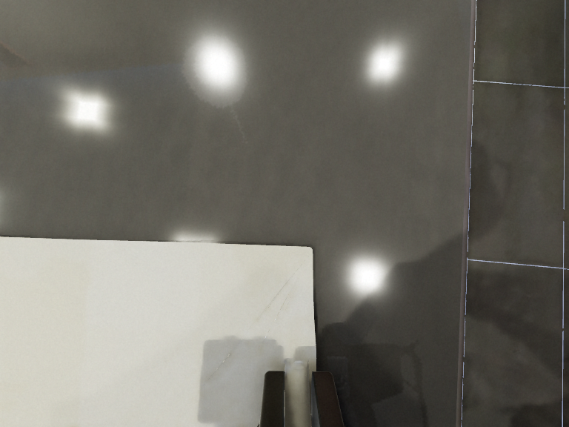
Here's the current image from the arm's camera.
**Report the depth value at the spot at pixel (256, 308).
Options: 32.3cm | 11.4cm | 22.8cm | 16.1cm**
11.4cm

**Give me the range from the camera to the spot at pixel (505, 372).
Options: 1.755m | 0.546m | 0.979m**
0.979m

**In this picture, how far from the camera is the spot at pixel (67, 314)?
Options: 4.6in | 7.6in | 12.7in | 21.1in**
4.6in

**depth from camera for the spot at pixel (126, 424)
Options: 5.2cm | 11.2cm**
11.2cm

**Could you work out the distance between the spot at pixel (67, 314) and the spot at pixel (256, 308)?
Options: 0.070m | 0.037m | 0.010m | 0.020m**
0.070m

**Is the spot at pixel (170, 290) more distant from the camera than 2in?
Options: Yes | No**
Yes

